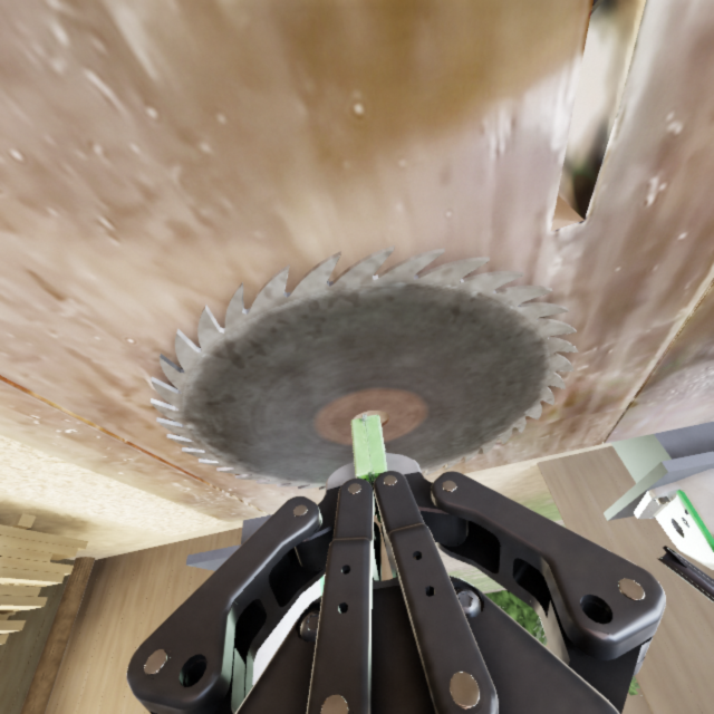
Prompt: camera to the circular saw blade @ x=296, y=403 distance pls
(A) 12 in (B) 9 in (C) 6 in
Response: (B) 9 in

Prompt: Now find how far the circular saw blade @ x=296, y=403 is from point x=307, y=533.
(A) 20 in (B) 10 in (C) 42 in (D) 5 in
Response: (D) 5 in

Prompt: Quick one: point x=446, y=295 or point x=422, y=533, which is farther out from the camera?
(A) point x=422, y=533 (B) point x=446, y=295
Response: (B) point x=446, y=295

Prompt: Estimate the distance from the camera to point x=336, y=582.
(A) 2 in (B) 3 in (C) 1 in
Response: (B) 3 in

Prompt: I wonder if point x=455, y=705 is further away from the camera than point x=518, y=296.
(A) No (B) Yes
Response: (A) No

Prompt: Could you tell me how far apart point x=446, y=295 and point x=336, y=582 really are?
(A) 23 in (B) 5 in (C) 11 in
Response: (B) 5 in

